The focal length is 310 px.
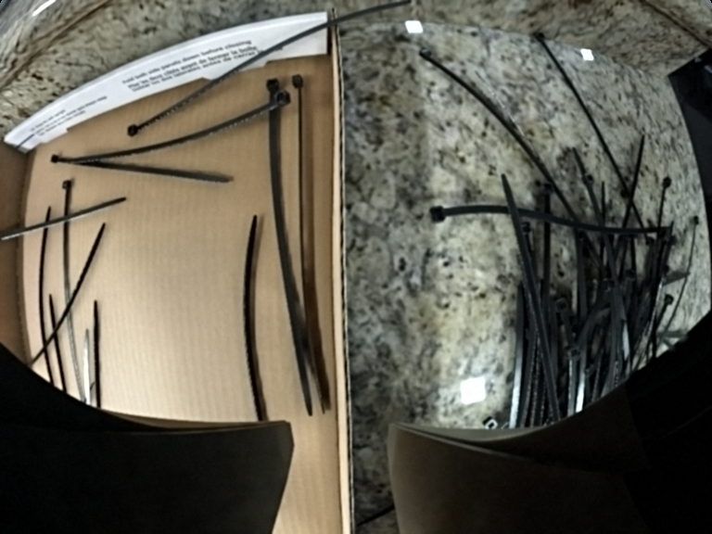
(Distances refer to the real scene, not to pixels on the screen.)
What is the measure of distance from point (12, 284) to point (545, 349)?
43.3 cm

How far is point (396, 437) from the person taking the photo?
6.6cm

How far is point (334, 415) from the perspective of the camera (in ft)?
0.530

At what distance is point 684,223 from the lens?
161mm

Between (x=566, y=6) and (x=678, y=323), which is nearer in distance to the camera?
(x=566, y=6)

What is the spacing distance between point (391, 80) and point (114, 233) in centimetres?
20.9

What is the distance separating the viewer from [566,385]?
146 millimetres

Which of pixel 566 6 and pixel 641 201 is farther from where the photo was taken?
pixel 641 201

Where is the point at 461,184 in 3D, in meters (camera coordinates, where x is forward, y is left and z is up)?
(0.163, -0.060, 0.047)

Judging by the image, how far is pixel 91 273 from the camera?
0.536 feet

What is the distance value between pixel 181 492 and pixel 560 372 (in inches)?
7.99

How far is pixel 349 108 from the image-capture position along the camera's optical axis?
0.538ft

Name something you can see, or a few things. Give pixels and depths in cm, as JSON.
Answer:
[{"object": "zip tie", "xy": [252, 238], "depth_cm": 15.9}]

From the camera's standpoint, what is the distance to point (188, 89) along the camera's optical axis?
6.41 inches

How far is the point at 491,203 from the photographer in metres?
0.163

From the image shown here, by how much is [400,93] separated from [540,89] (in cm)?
10.4

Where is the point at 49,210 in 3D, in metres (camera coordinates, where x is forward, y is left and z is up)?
(0.160, 0.256, 0.047)
